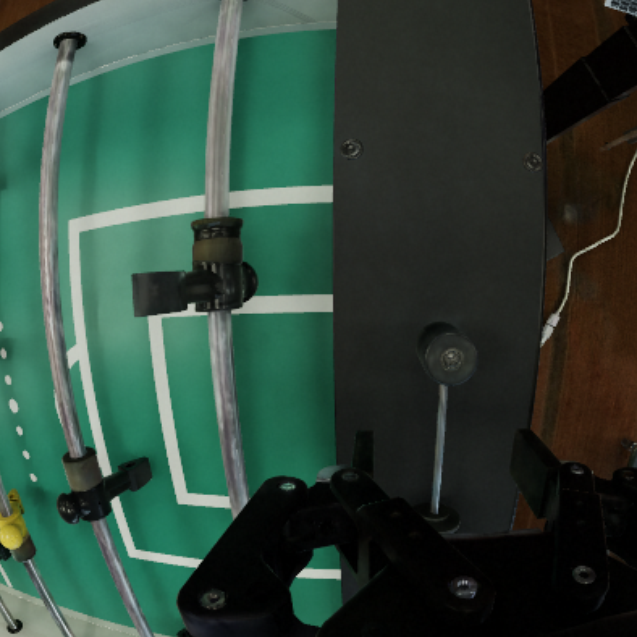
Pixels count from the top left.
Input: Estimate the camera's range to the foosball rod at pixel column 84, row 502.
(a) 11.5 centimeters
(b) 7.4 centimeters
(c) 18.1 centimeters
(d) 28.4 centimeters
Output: (d) 28.4 centimeters
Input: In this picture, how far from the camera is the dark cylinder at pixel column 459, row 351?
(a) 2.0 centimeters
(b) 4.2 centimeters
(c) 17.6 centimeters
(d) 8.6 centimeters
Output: (c) 17.6 centimeters
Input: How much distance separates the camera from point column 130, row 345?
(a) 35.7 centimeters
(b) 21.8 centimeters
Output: (a) 35.7 centimeters
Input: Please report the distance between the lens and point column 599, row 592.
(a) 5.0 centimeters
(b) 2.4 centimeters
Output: (a) 5.0 centimeters
